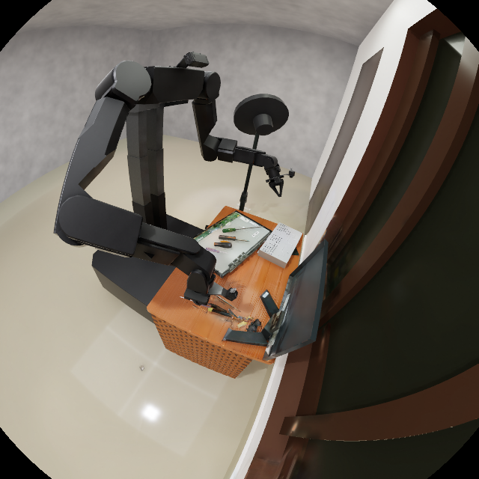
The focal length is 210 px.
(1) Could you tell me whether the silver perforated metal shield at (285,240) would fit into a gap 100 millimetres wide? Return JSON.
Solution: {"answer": false}
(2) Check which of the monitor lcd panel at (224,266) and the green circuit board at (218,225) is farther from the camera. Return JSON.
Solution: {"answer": "green circuit board"}
